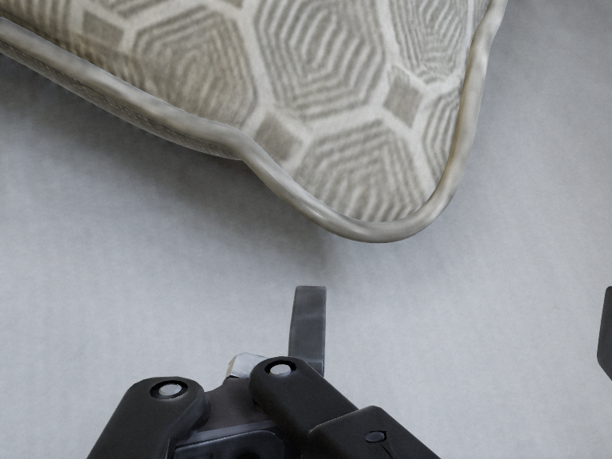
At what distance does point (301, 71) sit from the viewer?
20.1cm

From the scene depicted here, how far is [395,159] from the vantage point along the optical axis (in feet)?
0.690

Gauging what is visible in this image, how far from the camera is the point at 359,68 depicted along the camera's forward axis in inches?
7.99

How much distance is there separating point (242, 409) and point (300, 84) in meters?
0.116

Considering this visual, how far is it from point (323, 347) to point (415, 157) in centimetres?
10.1

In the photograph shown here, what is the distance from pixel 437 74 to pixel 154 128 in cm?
9.7

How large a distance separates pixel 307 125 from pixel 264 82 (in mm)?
18

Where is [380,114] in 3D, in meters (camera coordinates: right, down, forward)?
(0.023, -0.036, 0.207)

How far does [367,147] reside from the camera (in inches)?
8.19

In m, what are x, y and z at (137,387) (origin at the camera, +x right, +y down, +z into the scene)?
(-0.028, 0.027, 0.111)

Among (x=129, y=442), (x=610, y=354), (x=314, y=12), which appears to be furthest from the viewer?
(x=314, y=12)

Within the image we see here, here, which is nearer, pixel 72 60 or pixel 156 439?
pixel 156 439

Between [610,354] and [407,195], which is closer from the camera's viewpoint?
[610,354]

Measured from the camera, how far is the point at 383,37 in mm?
202

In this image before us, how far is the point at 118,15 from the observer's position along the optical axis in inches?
7.85

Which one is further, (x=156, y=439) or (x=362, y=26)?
(x=362, y=26)

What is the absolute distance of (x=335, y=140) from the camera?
20.6cm

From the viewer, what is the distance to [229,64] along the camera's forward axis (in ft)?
0.652

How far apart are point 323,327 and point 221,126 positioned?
0.087 m

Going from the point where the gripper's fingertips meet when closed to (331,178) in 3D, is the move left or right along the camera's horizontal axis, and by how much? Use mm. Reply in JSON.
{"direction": "left", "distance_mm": 29}

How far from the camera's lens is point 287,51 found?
199 millimetres

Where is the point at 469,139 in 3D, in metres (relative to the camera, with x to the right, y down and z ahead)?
(0.053, -0.029, 0.215)

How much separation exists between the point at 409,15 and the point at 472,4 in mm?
37

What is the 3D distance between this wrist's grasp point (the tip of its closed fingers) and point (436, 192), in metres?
0.058

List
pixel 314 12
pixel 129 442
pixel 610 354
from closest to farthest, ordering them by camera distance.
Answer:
pixel 129 442 < pixel 610 354 < pixel 314 12

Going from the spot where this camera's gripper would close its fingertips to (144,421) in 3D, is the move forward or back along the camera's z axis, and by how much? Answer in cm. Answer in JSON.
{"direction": "back", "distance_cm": 6.6}

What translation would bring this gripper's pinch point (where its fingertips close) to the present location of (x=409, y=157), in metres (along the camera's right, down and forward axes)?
(-0.004, -0.043, 0.044)
